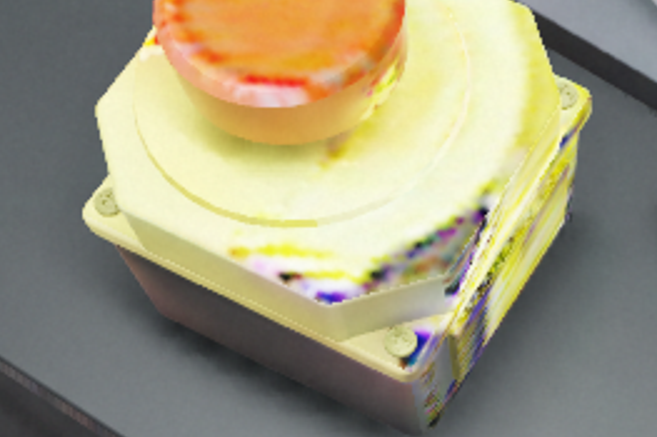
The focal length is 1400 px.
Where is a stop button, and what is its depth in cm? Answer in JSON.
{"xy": [345, 203], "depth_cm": 24.4}
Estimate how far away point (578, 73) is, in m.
0.340
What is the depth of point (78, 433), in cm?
123.3
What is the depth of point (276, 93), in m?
0.223
